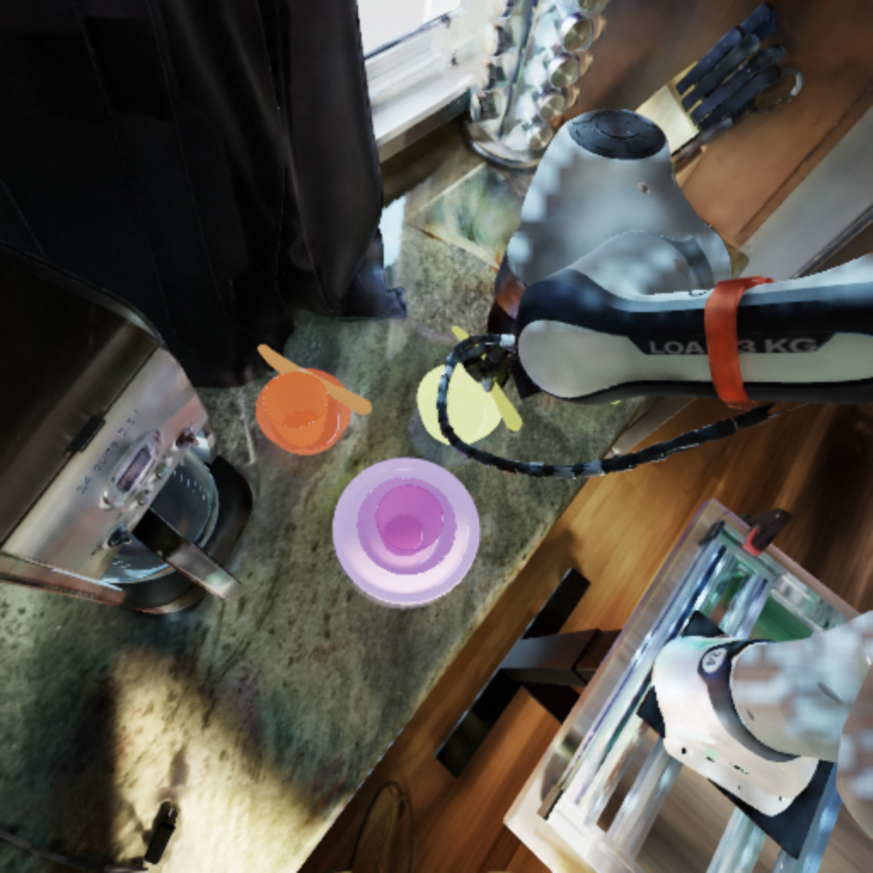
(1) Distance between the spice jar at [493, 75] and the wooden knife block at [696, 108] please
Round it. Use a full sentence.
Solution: The direct distance between the spice jar at [493, 75] and the wooden knife block at [696, 108] works out to 13 inches.
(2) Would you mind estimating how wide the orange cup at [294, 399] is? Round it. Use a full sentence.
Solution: The true width of the orange cup at [294, 399] is 3 inches.
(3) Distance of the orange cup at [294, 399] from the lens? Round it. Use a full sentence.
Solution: The camera sees the orange cup at [294, 399] at a depth of 26 inches.
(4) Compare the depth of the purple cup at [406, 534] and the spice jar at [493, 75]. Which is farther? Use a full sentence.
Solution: Looking at the purple cup at [406, 534] and the spice jar at [493, 75], the one further back is the spice jar.
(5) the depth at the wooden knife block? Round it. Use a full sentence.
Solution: The camera is separated from the wooden knife block by 31 inches.
